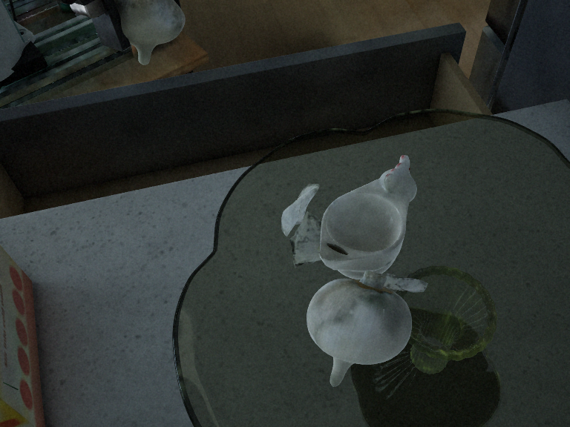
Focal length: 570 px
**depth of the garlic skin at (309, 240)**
357 millimeters

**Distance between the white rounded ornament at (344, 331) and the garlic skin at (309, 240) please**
91 millimeters

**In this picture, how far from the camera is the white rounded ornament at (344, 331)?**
277 millimeters

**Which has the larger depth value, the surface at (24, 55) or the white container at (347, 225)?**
the surface at (24, 55)

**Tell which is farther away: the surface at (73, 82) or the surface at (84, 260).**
the surface at (73, 82)

